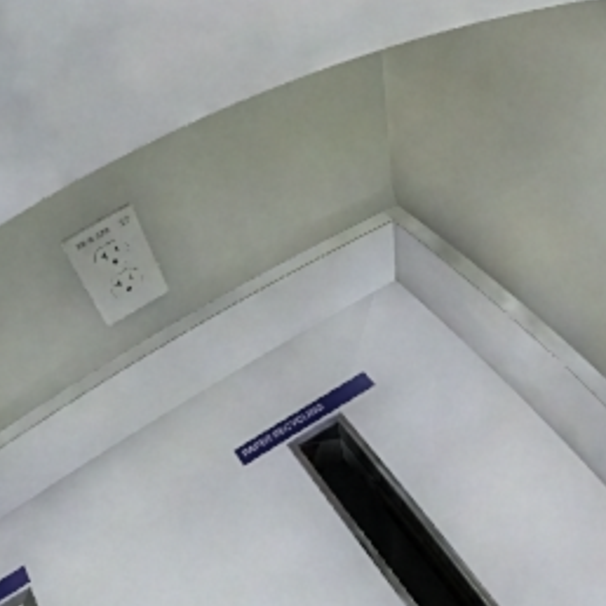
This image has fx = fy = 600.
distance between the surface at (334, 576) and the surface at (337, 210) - 0.40 meters
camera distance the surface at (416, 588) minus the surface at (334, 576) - 0.56 meters
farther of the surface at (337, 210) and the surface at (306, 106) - The surface at (337, 210)
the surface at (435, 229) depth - 0.68 meters
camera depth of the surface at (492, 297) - 0.61 meters
